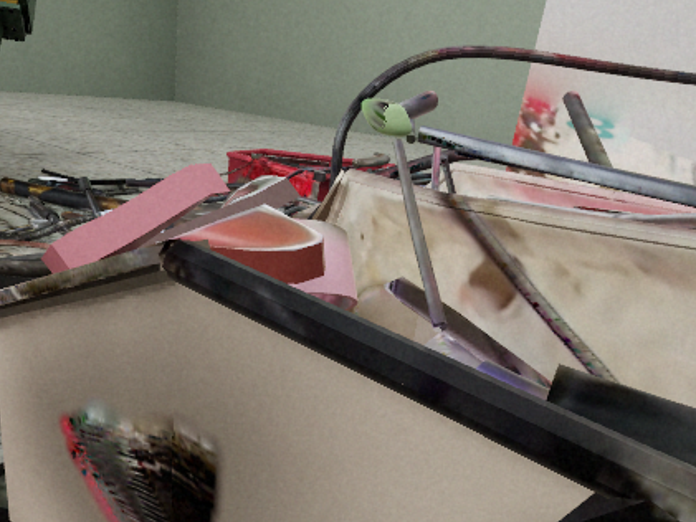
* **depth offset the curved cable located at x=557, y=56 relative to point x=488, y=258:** 0.063 m
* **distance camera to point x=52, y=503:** 0.182 m
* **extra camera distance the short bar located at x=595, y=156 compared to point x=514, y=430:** 0.248 m
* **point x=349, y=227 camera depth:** 0.379 m
